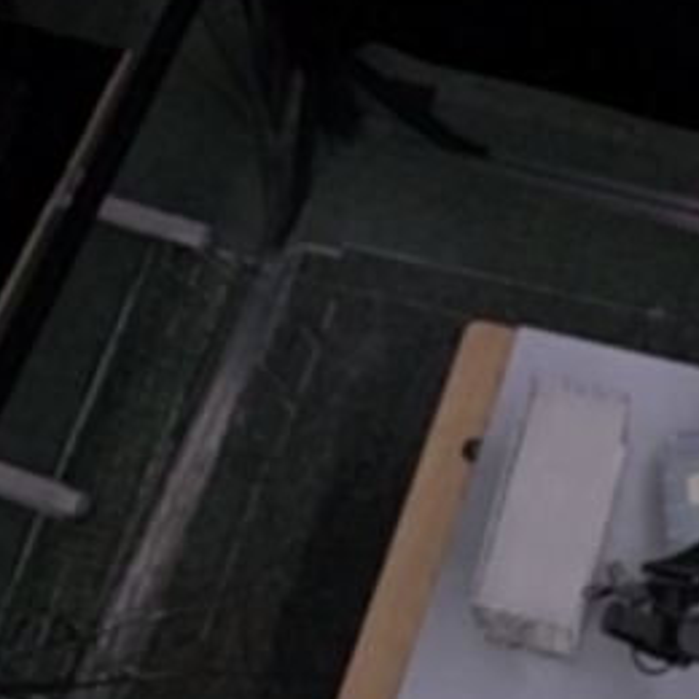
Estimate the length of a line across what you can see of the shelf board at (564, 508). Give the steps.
True span ≈ 15.2 cm
Edges: (505, 492), (599, 518)
Span in pixels = √((599 − 505)² + (518 − 492)²) = 98 px
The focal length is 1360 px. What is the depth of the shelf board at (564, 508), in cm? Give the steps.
Distance from the camera = focal length × true span / span in pixels = 1360 × 15.2 / 98 = 210.9 cm
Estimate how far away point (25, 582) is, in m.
3.118
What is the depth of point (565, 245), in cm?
321.8
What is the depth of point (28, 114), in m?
2.681
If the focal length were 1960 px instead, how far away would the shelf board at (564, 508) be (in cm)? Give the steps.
Distance from the camera = focal length × true span / span in pixels = 1960 × 15.2 / 98 = 304.0 cm
